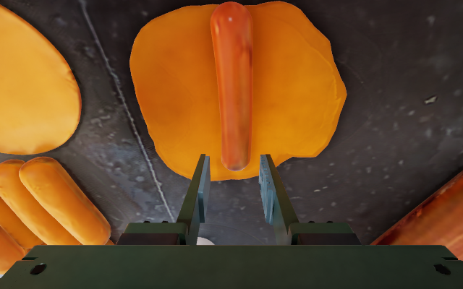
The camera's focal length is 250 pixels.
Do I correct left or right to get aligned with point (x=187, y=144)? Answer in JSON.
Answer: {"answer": "left"}
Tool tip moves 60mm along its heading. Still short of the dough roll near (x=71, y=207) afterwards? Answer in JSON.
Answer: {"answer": false}
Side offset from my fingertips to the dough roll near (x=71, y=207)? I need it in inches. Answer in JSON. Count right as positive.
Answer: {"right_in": -6.3}
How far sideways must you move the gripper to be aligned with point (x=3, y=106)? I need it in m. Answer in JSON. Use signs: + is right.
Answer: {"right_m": -0.189}
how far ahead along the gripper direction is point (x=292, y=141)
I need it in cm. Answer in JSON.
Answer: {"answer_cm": 2.5}
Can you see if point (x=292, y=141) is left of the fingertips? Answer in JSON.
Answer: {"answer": false}
